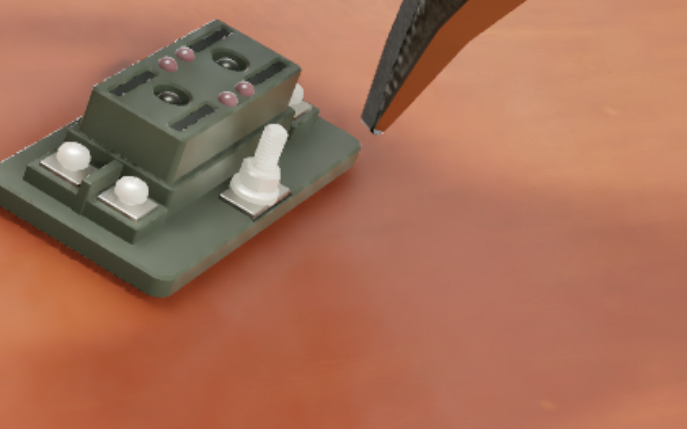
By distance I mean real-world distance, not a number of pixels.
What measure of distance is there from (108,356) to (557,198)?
16.4cm

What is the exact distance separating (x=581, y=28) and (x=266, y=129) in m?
0.19

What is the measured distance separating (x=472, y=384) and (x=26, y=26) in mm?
150

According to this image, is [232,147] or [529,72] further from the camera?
[529,72]

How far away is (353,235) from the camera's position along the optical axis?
63.4 cm

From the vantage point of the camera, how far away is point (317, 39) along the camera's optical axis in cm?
71.2

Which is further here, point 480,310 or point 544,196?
point 544,196

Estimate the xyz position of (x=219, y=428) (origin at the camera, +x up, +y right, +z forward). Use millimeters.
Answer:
(-43, -25, 551)

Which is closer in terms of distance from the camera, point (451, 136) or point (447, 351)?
point (447, 351)

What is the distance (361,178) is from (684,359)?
89 mm

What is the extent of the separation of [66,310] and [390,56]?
0.316 ft

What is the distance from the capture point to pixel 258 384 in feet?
1.87

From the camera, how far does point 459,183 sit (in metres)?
0.67

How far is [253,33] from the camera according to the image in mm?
703

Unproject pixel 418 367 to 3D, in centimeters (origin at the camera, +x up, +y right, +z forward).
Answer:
(-3.4, 1.6, 59.5)

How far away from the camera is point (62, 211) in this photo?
0.59m

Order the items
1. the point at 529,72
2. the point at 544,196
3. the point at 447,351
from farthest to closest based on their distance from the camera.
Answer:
the point at 529,72 → the point at 544,196 → the point at 447,351

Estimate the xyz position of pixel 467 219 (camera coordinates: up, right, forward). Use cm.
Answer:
(-0.1, 3.0, 65.8)

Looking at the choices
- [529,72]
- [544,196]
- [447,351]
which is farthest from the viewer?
[529,72]

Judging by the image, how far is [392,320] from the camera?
1.995 feet

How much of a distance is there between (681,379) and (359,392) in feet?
0.29

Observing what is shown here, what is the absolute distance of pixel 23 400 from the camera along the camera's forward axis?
0.54 m

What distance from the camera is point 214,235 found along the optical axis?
59.9 centimetres
